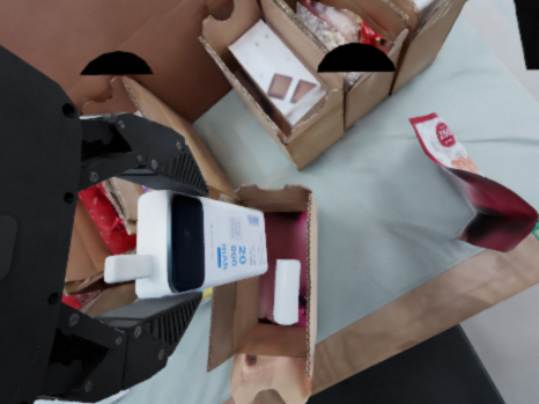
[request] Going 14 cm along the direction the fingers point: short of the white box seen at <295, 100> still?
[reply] yes
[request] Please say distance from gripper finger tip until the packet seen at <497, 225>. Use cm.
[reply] 40 cm
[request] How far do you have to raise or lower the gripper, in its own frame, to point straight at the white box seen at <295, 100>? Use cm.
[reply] up 21 cm
